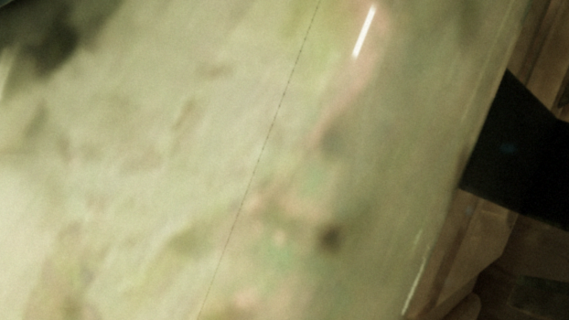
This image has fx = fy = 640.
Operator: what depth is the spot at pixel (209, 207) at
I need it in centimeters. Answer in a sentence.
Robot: Looking through the camera, the spot at pixel (209, 207) is about 6.2 centimeters away.
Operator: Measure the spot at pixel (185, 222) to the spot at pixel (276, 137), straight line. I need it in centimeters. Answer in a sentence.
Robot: Taking depth into account, the spot at pixel (185, 222) and the spot at pixel (276, 137) are 1.3 centimeters apart.
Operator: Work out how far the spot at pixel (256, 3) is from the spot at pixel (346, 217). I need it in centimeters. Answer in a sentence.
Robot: The straight-line distance between the spot at pixel (256, 3) and the spot at pixel (346, 217) is 2.2 centimeters.
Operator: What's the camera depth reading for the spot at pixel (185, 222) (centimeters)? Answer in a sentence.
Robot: From the viewpoint of this photo, the spot at pixel (185, 222) is 6.3 centimeters away.
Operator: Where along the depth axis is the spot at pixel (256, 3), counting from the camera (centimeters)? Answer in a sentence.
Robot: The z-distance from the camera to the spot at pixel (256, 3) is 6.2 centimeters.
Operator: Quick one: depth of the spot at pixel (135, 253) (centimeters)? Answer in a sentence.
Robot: From the viewpoint of this photo, the spot at pixel (135, 253) is 6.5 centimeters away.
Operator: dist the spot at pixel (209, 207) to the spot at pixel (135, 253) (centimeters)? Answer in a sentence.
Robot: The vector from the spot at pixel (209, 207) to the spot at pixel (135, 253) has a length of 1.0 centimeters.
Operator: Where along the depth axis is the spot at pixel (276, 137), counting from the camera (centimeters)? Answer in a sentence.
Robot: The range from the camera to the spot at pixel (276, 137) is 6.0 centimeters.
